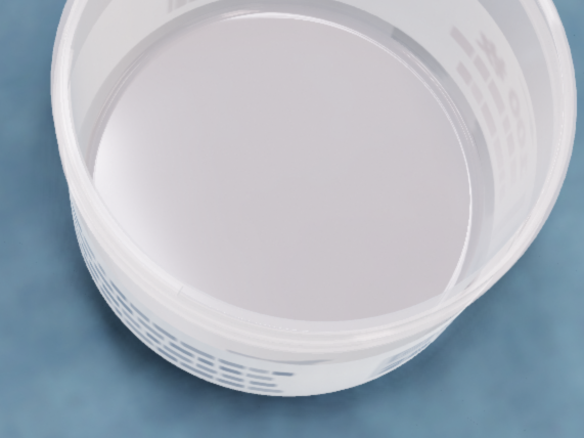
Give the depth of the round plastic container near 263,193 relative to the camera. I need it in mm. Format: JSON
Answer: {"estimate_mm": 186}
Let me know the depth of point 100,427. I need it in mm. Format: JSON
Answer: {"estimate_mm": 177}
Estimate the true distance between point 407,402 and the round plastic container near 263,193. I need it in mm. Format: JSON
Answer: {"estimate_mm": 33}
